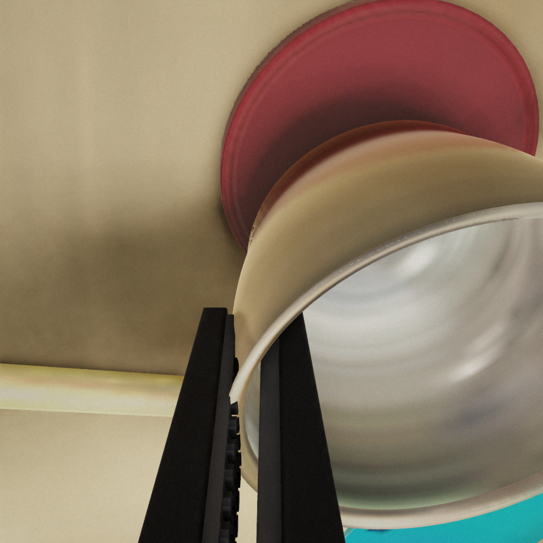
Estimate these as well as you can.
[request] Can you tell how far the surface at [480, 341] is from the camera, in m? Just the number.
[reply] 0.131
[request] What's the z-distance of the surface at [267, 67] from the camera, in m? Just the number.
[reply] 0.119
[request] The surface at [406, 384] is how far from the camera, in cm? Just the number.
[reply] 13.5
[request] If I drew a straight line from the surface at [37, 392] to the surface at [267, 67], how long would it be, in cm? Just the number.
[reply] 13.1
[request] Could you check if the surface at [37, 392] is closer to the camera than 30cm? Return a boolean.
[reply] True
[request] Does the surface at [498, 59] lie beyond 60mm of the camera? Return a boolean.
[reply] True
